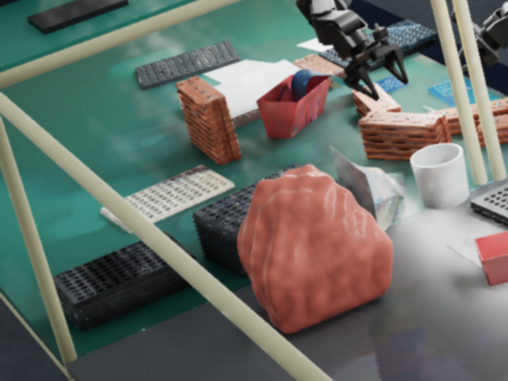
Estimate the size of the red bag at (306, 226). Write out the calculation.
True span ≈ 27.8 cm
Opposite edges: (284, 173), (341, 312)
Span in the image = √((341 - 284)² + (312 - 173)²) = 150 px
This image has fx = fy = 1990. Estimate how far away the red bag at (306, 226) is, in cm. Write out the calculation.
Depth = focal length × true span / span in the image = 1990 × 27.8 / 150 = 368.8 cm
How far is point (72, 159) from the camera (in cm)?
312.1
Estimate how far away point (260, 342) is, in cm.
244.0
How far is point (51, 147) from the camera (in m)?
3.197
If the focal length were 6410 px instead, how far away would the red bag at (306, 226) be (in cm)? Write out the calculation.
Depth = focal length × true span / span in the image = 6410 × 27.8 / 150 = 1188.0 cm
